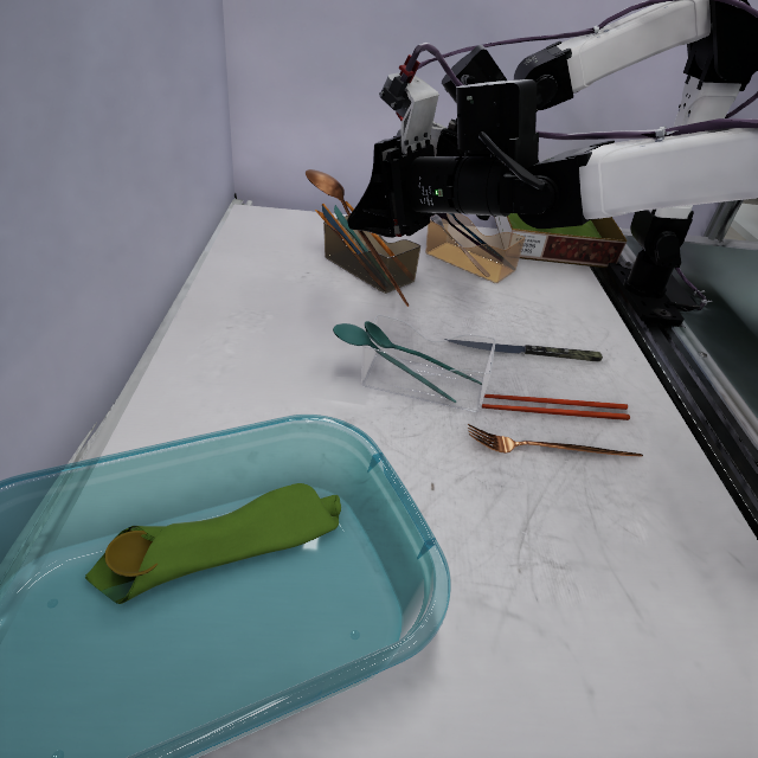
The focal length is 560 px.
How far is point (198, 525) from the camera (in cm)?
49.9
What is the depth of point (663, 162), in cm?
44.3
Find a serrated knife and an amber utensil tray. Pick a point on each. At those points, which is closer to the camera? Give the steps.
Serrated knife: pixel (503, 348), depth ≈ 81.3 cm
Amber utensil tray: pixel (470, 257), depth ≈ 97.8 cm
Compare the depths: 81.3 < 97.8
Closer to the camera: serrated knife
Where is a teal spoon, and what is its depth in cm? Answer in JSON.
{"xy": [352, 338], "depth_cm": 67.0}
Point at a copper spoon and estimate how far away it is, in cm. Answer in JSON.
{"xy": [328, 187], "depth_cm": 67.3}
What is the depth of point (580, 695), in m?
0.449
